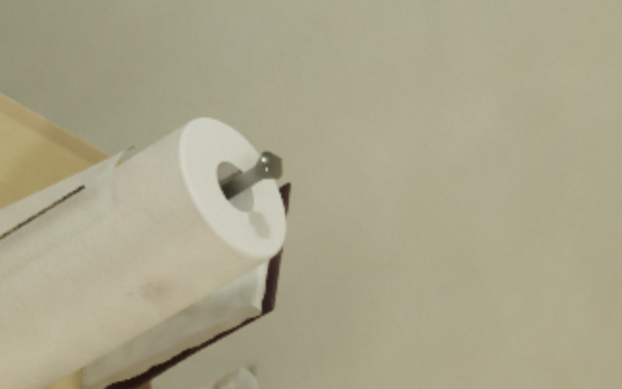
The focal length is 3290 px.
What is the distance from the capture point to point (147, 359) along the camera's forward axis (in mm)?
2657

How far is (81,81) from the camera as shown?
3140 millimetres

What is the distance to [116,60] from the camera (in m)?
3.117

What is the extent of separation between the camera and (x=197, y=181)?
243.3cm

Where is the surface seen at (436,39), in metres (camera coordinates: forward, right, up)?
(2.826, 0.107, 0.133)

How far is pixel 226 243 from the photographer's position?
243.1 cm

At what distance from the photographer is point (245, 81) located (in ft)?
9.760

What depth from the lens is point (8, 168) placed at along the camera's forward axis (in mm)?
2768

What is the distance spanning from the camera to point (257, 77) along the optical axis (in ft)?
9.732

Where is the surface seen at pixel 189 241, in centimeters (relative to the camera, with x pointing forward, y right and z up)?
(243.5, -9.0, -3.5)

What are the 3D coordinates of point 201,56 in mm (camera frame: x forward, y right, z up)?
(3033, -101, 127)

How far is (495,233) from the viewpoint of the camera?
2.681 metres
